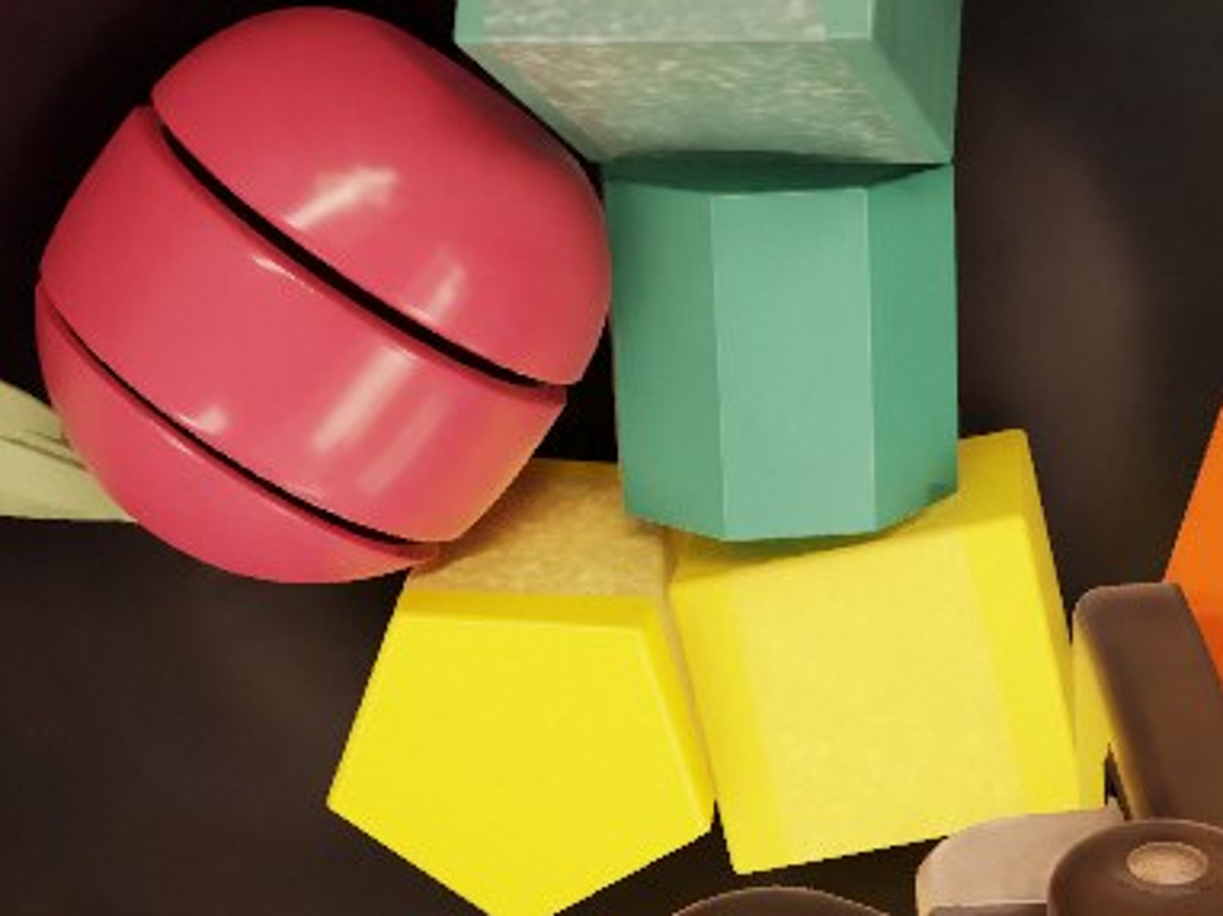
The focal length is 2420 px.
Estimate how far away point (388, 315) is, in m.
0.23
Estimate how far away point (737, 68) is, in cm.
22.2
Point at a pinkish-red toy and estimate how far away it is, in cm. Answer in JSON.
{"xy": [440, 152], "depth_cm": 23.1}
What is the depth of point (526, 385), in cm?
24.7
